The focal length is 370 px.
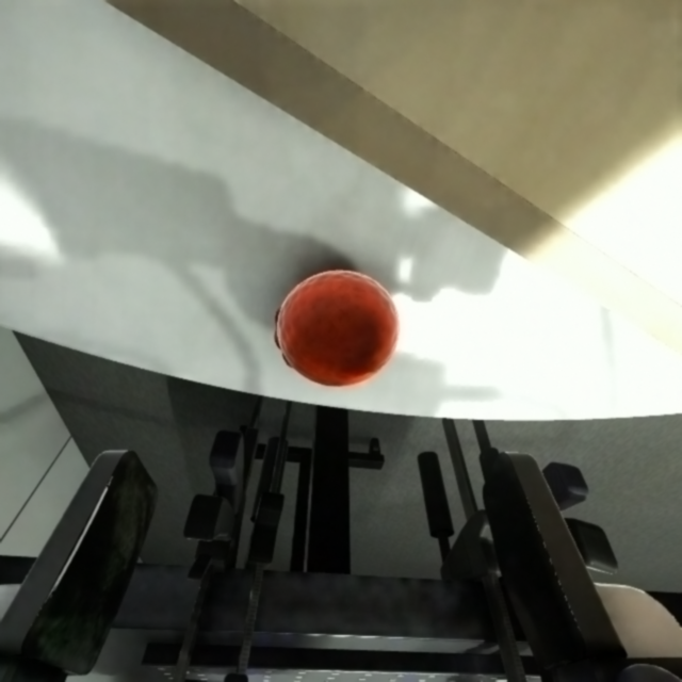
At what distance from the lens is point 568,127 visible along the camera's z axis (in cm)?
6.1

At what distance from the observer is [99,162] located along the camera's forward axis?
0.116 m

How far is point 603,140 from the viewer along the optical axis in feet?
0.204

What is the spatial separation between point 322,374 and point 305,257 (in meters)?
0.046

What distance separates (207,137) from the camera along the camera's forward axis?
11.1 centimetres

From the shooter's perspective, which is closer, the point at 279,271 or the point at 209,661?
the point at 279,271

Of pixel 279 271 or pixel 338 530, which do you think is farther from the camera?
pixel 338 530

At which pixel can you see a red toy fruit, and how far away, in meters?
[336, 348], 0.111 meters

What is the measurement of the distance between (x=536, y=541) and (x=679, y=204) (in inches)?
2.72

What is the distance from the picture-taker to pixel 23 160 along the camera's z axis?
0.116 metres

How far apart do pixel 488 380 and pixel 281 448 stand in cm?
21.0

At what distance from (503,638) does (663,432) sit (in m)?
1.649

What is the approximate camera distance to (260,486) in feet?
1.184

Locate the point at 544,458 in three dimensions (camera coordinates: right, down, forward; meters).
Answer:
(0.866, 0.502, 1.557)

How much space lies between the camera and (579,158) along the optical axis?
6.4 cm

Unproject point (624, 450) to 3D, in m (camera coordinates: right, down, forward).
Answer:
(1.174, 0.452, 1.510)

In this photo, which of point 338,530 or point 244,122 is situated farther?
point 338,530

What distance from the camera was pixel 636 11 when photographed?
0.052m
